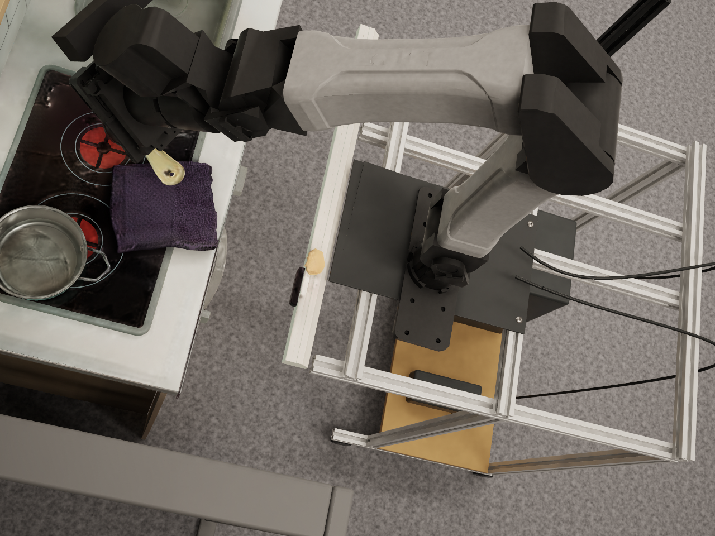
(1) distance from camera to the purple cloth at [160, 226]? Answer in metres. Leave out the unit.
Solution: 0.86
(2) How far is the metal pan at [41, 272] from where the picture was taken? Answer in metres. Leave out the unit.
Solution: 0.83
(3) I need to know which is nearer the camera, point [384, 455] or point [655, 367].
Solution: point [384, 455]
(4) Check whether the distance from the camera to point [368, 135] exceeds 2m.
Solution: no
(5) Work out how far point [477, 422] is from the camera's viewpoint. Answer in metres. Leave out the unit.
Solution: 1.03
